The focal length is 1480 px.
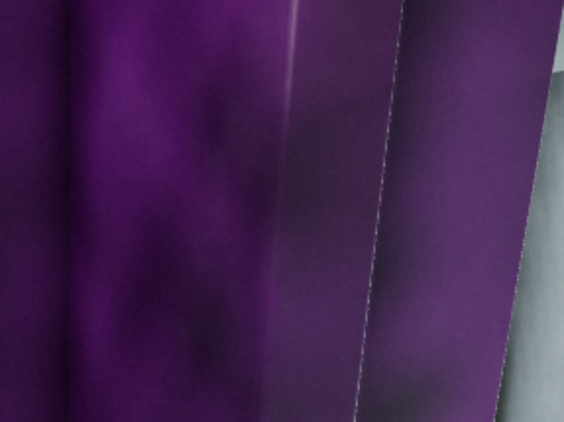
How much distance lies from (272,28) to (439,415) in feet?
0.131

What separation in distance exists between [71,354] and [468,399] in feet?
0.081

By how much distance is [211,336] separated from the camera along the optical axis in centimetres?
5.2

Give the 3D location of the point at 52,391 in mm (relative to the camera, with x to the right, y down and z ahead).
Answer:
(-10, 8, 66)

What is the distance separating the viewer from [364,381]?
0.076 meters

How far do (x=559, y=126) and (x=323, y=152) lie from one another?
3.7 centimetres

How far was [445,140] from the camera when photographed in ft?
0.234

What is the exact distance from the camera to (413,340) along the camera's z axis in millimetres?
76

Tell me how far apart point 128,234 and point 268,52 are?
0.048 ft

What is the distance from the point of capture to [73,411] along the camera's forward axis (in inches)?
2.62

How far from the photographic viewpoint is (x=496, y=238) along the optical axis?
76 millimetres

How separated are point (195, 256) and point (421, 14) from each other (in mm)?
21

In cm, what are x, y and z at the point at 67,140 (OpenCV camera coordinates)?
(-0.9, -0.3, 6.1)

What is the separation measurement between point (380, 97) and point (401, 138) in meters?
0.024

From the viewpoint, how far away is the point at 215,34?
0.048 m

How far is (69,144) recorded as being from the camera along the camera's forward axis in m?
0.061

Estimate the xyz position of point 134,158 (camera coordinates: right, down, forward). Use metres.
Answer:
(-0.006, -0.002, 0.055)

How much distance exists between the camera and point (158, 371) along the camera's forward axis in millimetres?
57
